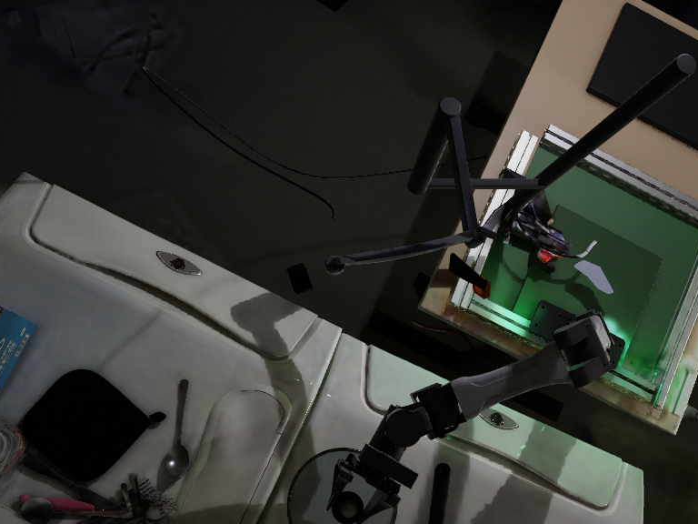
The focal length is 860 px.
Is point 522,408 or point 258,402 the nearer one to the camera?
point 258,402

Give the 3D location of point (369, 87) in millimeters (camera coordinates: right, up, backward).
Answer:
(64, 544, -2681)

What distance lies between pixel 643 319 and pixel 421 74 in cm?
119.2

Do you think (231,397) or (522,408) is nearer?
(231,397)

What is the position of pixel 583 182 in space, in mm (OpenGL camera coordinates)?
(517, 176, -1897)

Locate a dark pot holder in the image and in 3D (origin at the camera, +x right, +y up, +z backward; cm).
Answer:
(83, 429), at (-46.6, -29.4, -150.0)

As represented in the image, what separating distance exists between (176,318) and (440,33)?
1.57 meters

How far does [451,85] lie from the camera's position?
2.73 meters

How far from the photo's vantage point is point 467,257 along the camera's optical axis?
5.874 ft

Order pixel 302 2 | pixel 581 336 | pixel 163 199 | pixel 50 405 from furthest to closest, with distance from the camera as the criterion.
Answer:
pixel 302 2 → pixel 163 199 → pixel 50 405 → pixel 581 336

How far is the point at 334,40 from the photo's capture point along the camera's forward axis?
2.69 metres

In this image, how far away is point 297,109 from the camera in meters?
2.63

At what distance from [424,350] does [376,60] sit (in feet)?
3.04

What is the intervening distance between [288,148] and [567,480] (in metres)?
1.36

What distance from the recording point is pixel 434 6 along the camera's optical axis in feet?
9.08

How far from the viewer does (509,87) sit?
2.76 metres

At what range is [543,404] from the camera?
98.43 inches

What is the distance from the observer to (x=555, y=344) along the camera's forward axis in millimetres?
1338
